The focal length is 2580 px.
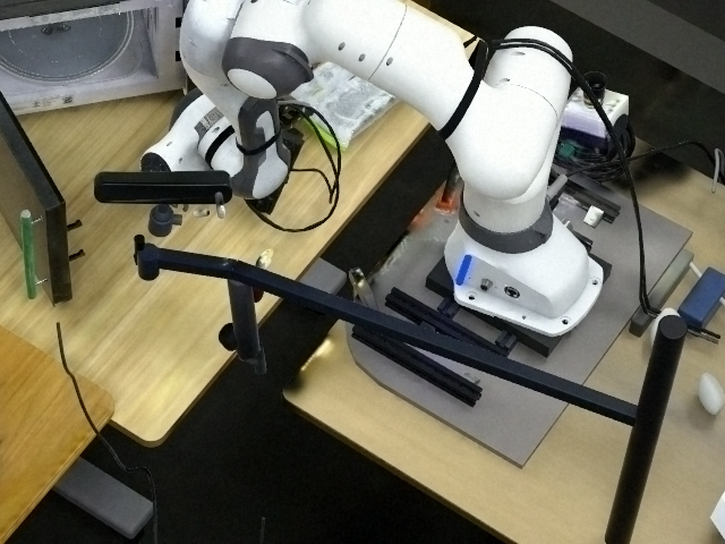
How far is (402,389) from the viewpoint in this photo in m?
3.529

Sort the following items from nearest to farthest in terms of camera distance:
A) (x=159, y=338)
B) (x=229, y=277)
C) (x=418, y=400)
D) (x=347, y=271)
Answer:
(x=229, y=277) < (x=418, y=400) < (x=159, y=338) < (x=347, y=271)

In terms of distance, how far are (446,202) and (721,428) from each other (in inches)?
20.13

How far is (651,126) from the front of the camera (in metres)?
4.890

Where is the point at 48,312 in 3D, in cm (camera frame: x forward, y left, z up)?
(378.6, 46.2, -5.9)

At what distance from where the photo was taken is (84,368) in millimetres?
3735

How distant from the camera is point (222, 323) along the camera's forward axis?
3.794 metres

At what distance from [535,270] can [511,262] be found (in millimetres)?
34

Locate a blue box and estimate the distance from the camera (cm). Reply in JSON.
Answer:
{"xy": [700, 314], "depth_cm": 358.1}

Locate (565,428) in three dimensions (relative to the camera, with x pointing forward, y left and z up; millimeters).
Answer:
(3520, -277, -214)

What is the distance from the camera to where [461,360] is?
10.557 feet

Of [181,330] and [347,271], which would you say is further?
[347,271]

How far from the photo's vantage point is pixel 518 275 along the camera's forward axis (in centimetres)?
349.8

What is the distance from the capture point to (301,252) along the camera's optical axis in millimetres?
3874

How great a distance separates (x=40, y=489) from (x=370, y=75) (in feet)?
2.482

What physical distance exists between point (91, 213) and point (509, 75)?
85.7cm

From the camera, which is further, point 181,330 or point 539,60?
point 181,330

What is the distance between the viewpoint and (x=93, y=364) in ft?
12.271
